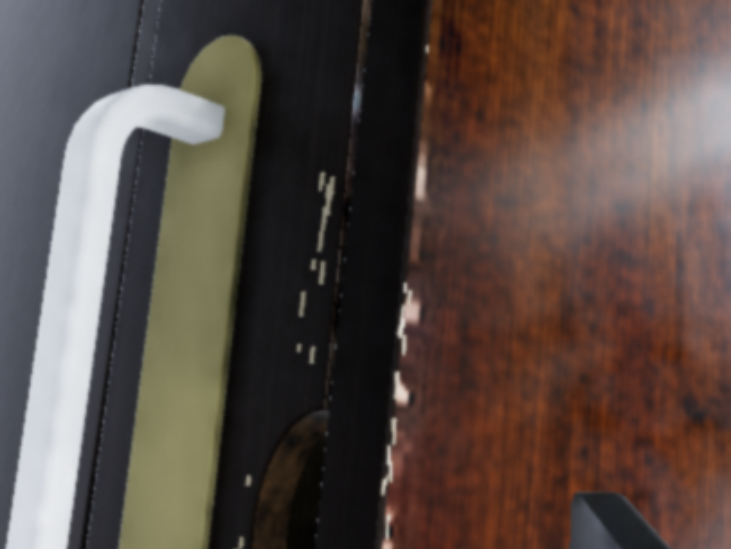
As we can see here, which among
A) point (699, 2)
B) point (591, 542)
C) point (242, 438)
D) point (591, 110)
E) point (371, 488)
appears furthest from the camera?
point (699, 2)

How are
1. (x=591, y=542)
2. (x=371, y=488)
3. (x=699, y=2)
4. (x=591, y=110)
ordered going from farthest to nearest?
(x=699, y=2), (x=591, y=110), (x=371, y=488), (x=591, y=542)

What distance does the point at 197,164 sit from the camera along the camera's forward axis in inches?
10.22

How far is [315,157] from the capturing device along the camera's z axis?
9.26 inches

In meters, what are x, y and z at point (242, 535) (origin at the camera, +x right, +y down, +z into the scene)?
(-0.023, 0.049, 0.228)

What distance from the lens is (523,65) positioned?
0.240 meters

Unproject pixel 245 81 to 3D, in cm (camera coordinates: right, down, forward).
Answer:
(-2.5, -4.1, 25.3)

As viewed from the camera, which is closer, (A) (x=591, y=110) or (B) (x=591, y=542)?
(B) (x=591, y=542)

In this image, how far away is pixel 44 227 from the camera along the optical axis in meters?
0.308

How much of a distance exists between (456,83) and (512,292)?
0.041 m

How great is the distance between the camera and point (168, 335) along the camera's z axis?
254 mm

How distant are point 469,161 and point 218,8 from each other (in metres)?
0.079

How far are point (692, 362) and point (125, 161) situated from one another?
140mm

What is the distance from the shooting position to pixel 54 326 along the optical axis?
228 millimetres

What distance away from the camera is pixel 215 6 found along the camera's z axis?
0.271m

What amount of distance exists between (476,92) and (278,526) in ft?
0.298

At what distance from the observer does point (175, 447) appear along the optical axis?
0.244m

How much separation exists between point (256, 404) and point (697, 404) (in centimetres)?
10.5

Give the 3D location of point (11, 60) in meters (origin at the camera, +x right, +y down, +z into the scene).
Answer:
(-0.103, -0.062, 0.344)

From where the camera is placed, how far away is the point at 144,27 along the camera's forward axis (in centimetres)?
29.4

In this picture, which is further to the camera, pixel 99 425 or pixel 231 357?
pixel 99 425

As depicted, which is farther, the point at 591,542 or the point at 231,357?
the point at 231,357

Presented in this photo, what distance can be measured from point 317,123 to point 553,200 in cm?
5.0
